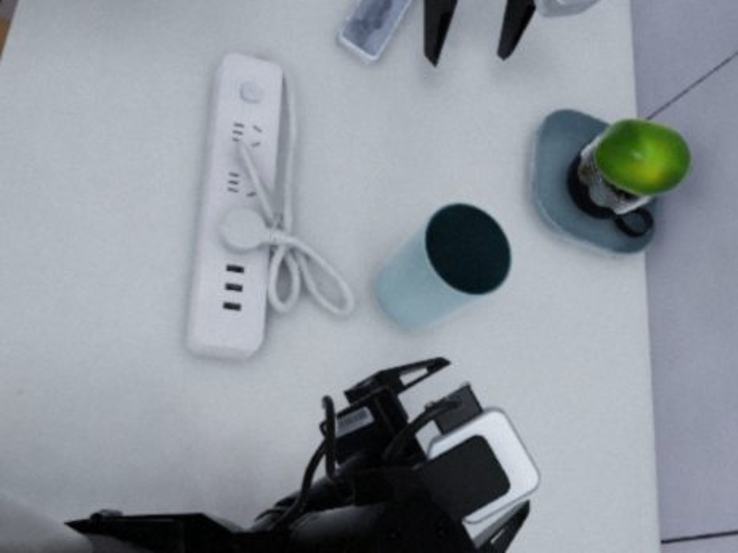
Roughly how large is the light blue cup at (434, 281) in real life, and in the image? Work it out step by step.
Physical size ≈ 11.5 cm
Endpoints: (394, 322), (497, 219)
Size in pixels = √((497 - 394)² + (322 - 219)²) = 146 px
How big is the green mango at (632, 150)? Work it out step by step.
Physical size ≈ 8.0 cm
Endpoints: (601, 135), (685, 177)
Size in pixels = √((685 - 601)² + (177 - 135)²) = 94 px
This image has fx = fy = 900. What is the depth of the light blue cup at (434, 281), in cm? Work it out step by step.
Depth = focal length × physical size / size in pixels = 900 × 11.5 / 146 = 70.9 cm
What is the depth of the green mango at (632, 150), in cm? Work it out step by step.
Depth = focal length × physical size / size in pixels = 900 × 8.0 / 94 = 76.6 cm
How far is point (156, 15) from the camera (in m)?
0.722
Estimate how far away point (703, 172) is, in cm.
80.3
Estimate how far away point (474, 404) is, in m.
0.413
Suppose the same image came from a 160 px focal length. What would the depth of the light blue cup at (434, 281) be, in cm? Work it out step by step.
Depth = focal length × physical size / size in pixels = 160 × 11.5 / 146 = 12.6 cm
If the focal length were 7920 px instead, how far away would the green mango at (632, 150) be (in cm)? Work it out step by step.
Depth = focal length × physical size / size in pixels = 7920 × 8.0 / 94 = 674.0 cm
